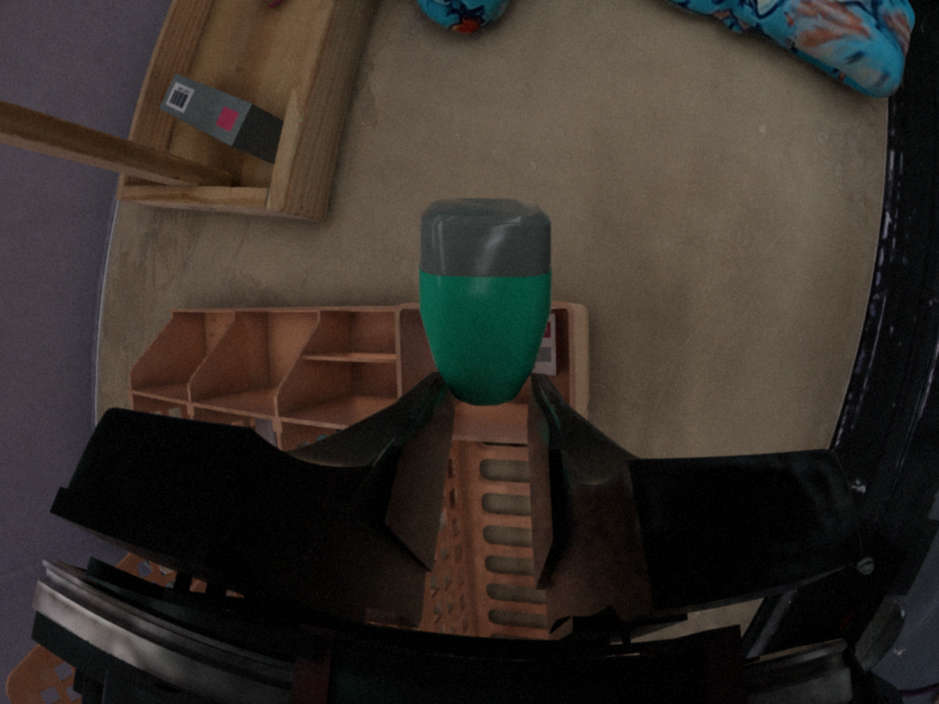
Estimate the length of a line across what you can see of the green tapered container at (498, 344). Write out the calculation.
Physical size ≈ 3.3 cm
Opposite edges: (419, 302), (551, 302)
Size in the image = 551 - 419 = 132 px
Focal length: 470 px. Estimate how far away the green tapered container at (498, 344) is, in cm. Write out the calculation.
Depth = focal length · physical size / size in the image = 470 · 3.3 / 132 = 11.8 cm
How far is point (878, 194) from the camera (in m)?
0.247
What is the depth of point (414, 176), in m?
0.316
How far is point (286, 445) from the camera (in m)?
0.241
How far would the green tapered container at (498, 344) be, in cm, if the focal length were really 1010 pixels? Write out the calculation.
Depth = focal length · physical size / size in the image = 1010 · 3.3 / 132 = 25.2 cm
